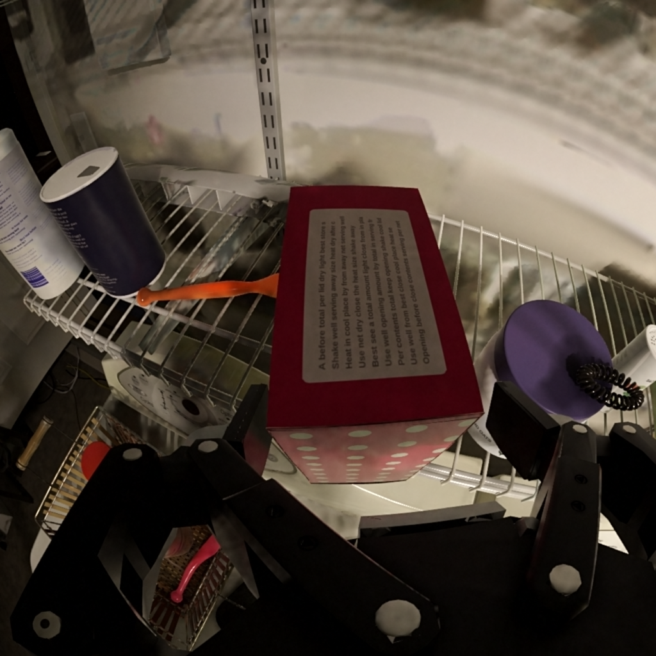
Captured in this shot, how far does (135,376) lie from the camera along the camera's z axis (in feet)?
1.593

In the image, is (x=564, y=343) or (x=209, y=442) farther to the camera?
(x=564, y=343)

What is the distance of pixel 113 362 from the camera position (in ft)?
1.623

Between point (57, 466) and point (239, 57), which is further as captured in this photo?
point (57, 466)

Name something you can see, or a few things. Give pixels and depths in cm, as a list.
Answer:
- dark blue canister (84,208): 21.2 cm
- pink box (343,327): 11.0 cm
- orange stick (184,293): 29.7 cm
- wire basket (186,601): 36.9 cm
- pink stick (202,554): 40.5 cm

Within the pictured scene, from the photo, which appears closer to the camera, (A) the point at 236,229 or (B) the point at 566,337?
(B) the point at 566,337

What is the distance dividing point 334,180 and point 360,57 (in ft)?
0.577

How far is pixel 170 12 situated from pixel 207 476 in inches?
19.95

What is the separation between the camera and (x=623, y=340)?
42.5 centimetres

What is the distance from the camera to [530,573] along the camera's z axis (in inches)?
1.33

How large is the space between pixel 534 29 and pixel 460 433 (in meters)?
0.359

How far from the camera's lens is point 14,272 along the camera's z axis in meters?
1.036

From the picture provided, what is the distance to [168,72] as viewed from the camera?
1.106 ft

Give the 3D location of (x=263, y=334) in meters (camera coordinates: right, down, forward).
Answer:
(-0.168, 0.016, 0.865)

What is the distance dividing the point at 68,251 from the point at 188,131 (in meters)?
0.258

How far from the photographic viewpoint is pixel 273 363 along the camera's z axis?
10.4cm

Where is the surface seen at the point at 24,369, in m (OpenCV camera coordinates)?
(-1.573, 0.218, 1.223)

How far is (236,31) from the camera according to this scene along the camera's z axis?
0.905ft
